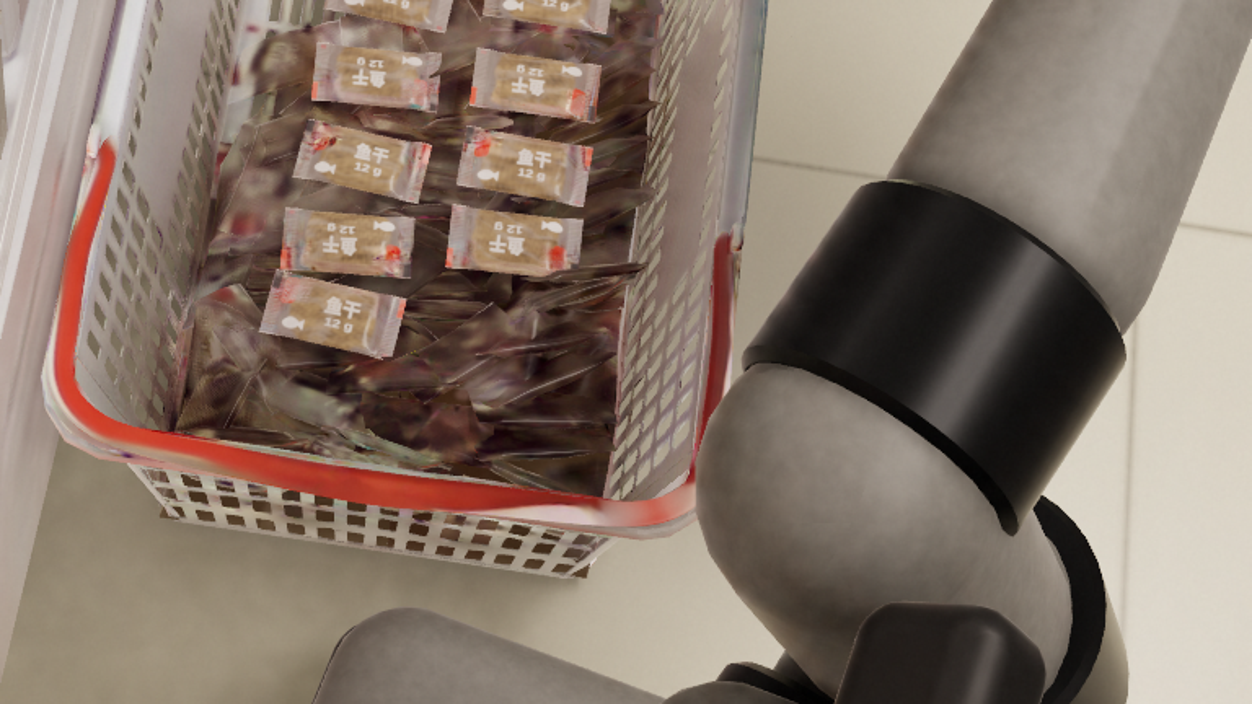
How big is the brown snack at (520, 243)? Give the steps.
True span ≈ 7.3 cm
Endpoints: (448, 235), (580, 250)
Span in the image = √((580 − 448)² + (250 − 235)²) = 133 px
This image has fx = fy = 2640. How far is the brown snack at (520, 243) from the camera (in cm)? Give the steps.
Distance from the camera = focal length × true span / span in the image = 2640 × 7.3 / 133 = 144.9 cm
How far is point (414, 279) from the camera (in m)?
1.482
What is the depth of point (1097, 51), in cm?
71.0
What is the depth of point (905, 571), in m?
0.675
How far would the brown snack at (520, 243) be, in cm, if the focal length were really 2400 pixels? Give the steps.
Distance from the camera = focal length × true span / span in the image = 2400 × 7.3 / 133 = 131.7 cm
